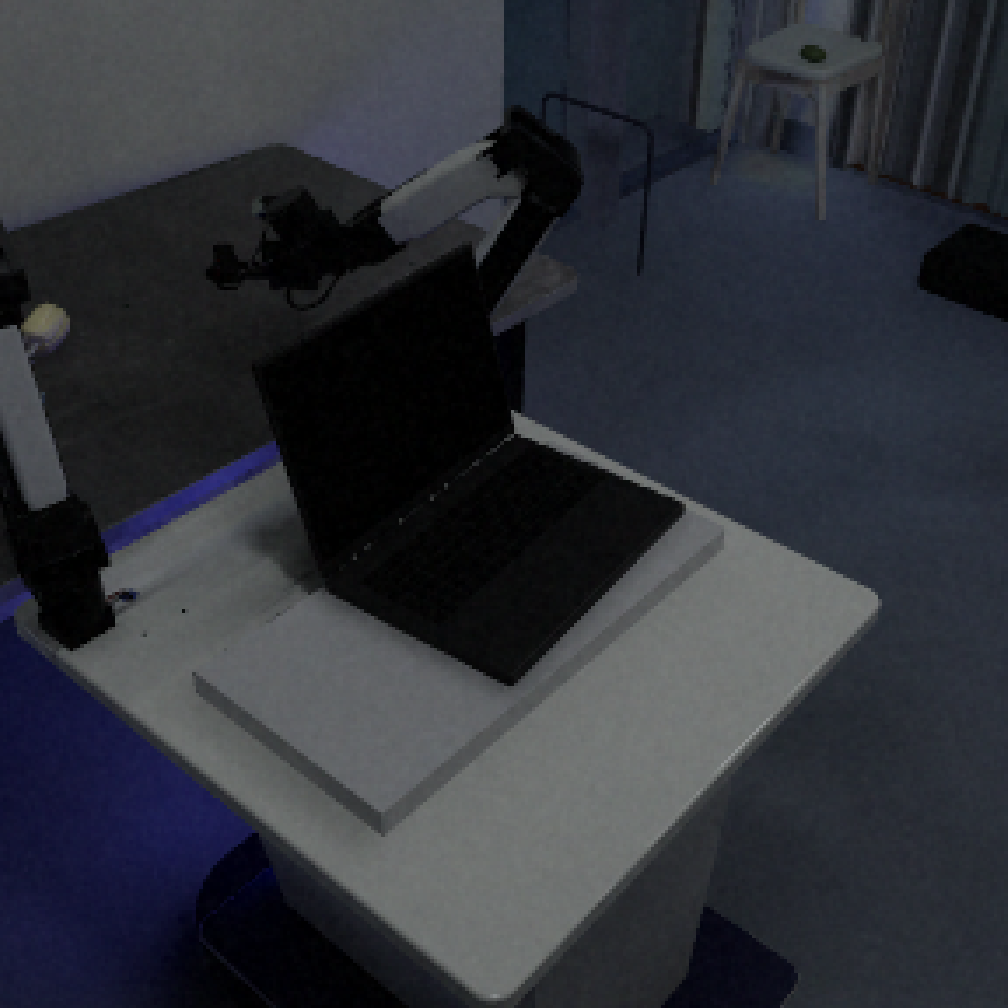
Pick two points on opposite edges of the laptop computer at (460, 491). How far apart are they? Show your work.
Actual size ≈ 41.1 cm
Edges: (322, 322), (569, 626)
Size in the image = √((569 - 322)² + (626 - 322)²) = 392 px
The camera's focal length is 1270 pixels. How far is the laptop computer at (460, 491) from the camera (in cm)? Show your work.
Depth = focal length × actual size / size in the image = 1270 × 41.1 / 392 = 133.2 cm
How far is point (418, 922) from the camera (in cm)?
108.8
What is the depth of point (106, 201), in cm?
220.3
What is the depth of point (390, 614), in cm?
132.8
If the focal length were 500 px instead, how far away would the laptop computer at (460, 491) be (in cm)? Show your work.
Depth = focal length × actual size / size in the image = 500 × 41.1 / 392 = 52.4 cm
